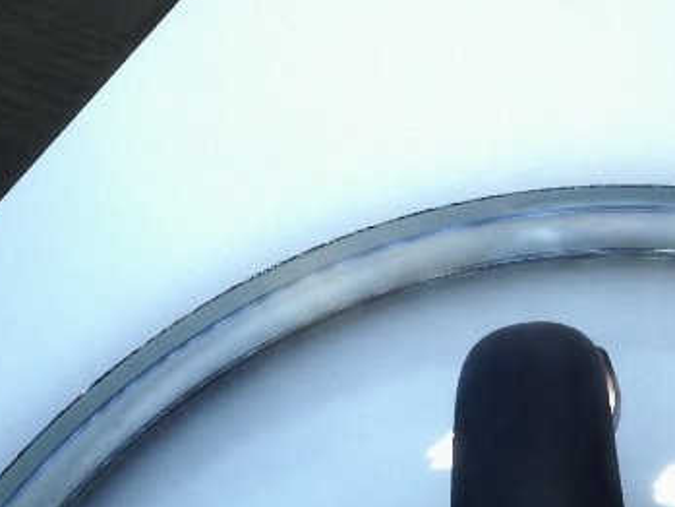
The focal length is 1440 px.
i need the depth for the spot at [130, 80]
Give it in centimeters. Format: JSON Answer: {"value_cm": 23.5}
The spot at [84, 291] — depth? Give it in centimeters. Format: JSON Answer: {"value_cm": 21.1}
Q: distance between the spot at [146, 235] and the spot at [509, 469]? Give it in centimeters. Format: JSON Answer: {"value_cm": 12.3}
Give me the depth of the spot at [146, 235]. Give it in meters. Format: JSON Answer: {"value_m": 0.215}
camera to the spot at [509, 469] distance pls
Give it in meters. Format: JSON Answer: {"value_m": 0.099}
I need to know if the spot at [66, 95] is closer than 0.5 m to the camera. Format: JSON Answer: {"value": false}
